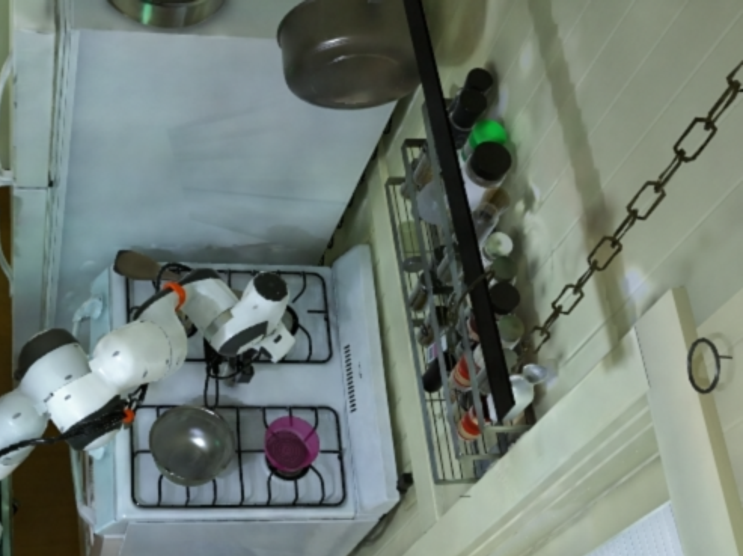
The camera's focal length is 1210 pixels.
Q: Determine the physical width of the metal container located at (193, 451). Tell me briefly.
A: Close to 0.17 m.
Q: The freezer door located at (32, 61) — depth? Answer in a sentence.
A: It's 2.12 m away.
